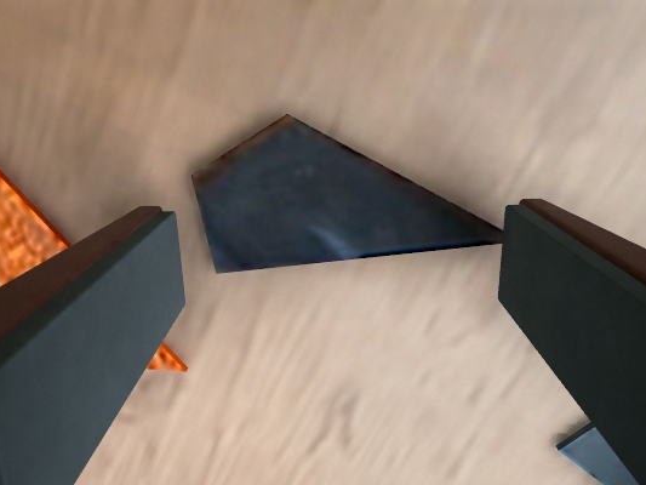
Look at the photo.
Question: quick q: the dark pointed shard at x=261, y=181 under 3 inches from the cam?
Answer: No.

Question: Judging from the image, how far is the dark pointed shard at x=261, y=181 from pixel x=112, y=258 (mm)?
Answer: I'd say 39 millimeters.

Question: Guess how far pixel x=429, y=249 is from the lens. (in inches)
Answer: The camera is 4.3 inches from pixel x=429, y=249.

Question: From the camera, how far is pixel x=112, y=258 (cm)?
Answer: 7.4 centimeters from the camera.

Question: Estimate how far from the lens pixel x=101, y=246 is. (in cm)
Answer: I'd say 7.6 centimeters.

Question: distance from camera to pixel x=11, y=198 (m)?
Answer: 0.108 meters.

